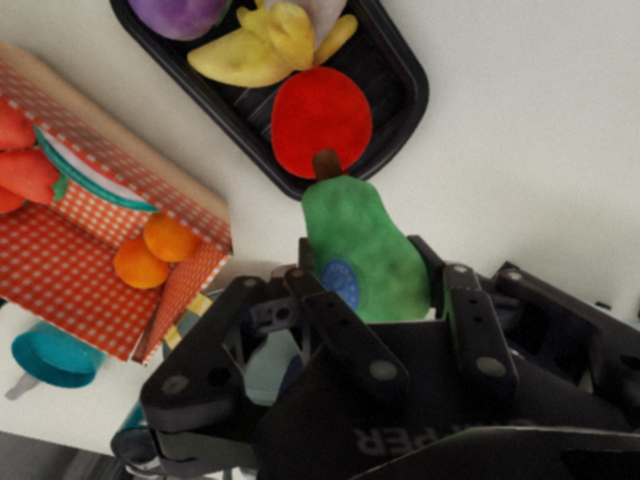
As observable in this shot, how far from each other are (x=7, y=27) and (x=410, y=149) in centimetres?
37.0

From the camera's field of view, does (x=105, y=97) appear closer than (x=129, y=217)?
Yes

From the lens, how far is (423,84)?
0.815ft

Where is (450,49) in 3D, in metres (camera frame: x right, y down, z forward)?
(0.108, -0.159, 0.263)

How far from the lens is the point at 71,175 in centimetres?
26.1

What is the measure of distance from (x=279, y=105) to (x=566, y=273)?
1.206 feet

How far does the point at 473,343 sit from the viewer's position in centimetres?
8.1

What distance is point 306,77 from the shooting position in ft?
0.703

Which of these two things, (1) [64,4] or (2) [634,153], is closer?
(1) [64,4]

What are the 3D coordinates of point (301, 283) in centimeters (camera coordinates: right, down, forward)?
(-0.7, 1.6, 11.4)

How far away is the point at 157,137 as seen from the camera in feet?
0.979

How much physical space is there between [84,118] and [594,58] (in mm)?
421

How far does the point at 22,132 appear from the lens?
25.3cm

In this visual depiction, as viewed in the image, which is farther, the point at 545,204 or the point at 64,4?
the point at 545,204

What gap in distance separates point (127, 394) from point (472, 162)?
23.27 inches

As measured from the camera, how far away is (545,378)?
0.080 m

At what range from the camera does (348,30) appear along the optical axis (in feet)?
0.764
